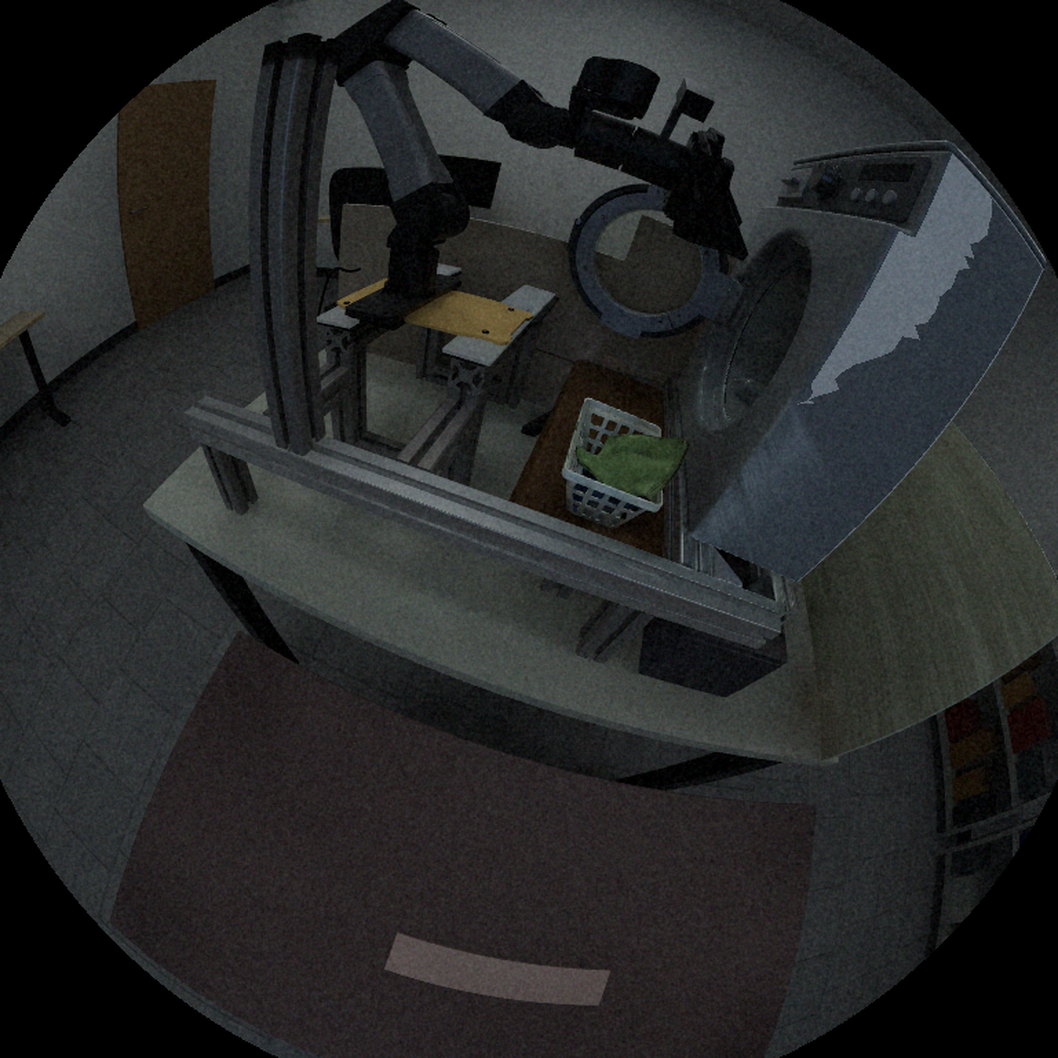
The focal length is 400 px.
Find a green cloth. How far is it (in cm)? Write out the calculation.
Pixel: (637, 464)
Edges: (577, 460), (679, 468)
Span in pixels = √((679 - 577)² + (468 - 460)²) = 102 px
True span ≈ 10.3 cm
Distance = focal length × true span / span in pixels = 400 × 10.3 / 102 = 40.4 cm
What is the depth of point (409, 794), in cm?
31.9
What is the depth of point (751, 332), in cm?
46.9
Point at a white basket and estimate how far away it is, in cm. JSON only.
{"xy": [597, 407], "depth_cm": 45.5}
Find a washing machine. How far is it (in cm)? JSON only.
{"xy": [890, 287], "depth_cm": 16.3}
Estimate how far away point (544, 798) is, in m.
0.346
